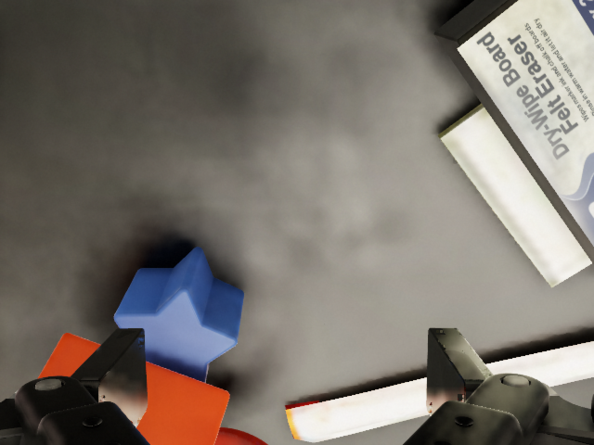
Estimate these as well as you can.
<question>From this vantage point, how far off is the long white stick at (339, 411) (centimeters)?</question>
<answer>about 28.2 centimeters</answer>
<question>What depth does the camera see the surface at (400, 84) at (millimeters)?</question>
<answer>about 243 millimeters</answer>
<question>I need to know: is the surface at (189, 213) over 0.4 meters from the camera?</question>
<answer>no</answer>
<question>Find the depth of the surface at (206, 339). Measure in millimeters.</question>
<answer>about 232 millimeters</answer>
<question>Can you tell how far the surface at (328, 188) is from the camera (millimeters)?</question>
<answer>about 256 millimeters</answer>
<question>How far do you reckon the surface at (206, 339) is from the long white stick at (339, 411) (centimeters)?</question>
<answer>about 8.0 centimeters</answer>
